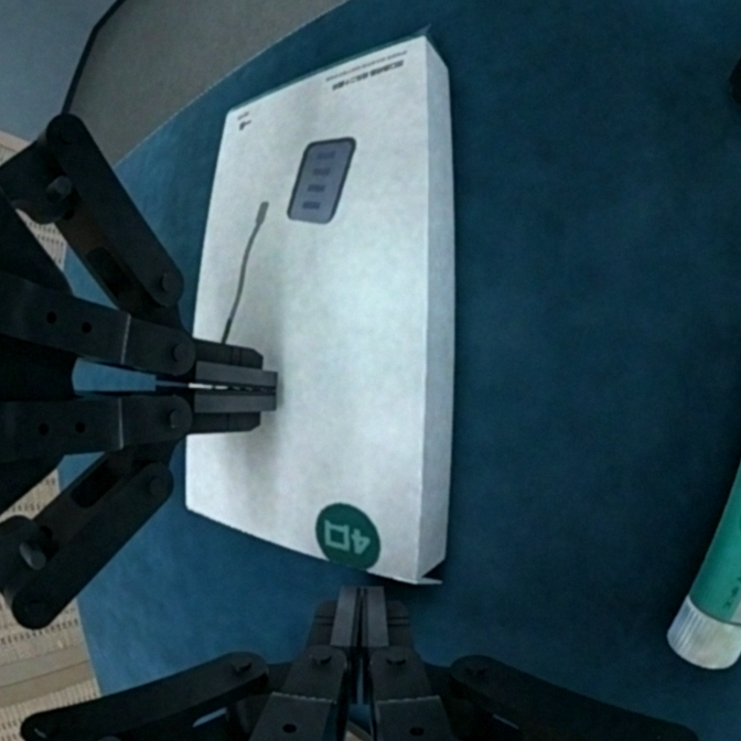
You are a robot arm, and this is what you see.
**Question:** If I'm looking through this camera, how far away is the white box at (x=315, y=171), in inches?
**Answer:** 6.3 inches.

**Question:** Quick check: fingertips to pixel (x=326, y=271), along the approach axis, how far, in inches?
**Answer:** 0.7 inches.

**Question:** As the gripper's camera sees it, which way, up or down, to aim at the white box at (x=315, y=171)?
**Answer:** Up.

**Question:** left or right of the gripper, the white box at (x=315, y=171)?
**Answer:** Left.

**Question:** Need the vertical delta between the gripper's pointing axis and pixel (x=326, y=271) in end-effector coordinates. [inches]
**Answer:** Up: 4.5 inches.

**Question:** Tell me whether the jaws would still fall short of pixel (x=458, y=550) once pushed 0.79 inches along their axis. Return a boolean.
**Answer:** False

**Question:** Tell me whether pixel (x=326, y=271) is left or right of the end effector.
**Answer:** Left.

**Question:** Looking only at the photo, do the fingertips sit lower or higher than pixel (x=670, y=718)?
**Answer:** Higher.

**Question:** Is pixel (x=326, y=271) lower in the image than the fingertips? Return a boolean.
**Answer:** False.

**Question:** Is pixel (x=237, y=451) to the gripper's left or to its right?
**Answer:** Left.

